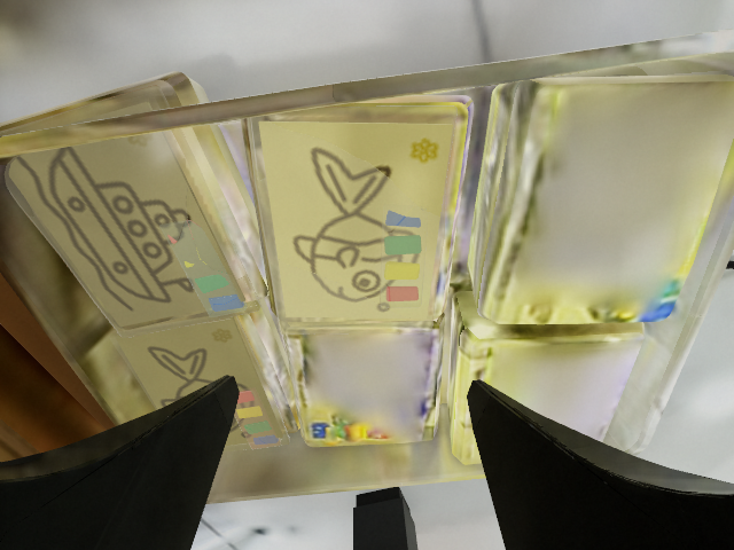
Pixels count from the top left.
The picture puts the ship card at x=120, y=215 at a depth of 199 mm.
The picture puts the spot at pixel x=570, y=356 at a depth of 235 mm.
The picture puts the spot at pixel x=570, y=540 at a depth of 80 mm.
